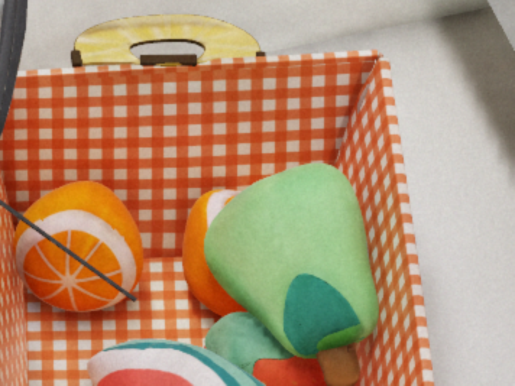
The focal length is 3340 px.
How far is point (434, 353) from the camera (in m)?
1.442
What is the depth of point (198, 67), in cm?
141.7
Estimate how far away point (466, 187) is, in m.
1.509
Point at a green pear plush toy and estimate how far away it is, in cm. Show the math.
Pixel: (320, 253)
Endpoints: (241, 192), (377, 320)
Apparent span = sqrt((377 - 241)**2 + (320 - 192)**2) = 187 px
Actual span ~ 7.7 cm
Depth = focal length * actual span / apparent span = 3340 * 7.7 / 187 = 137.5 cm
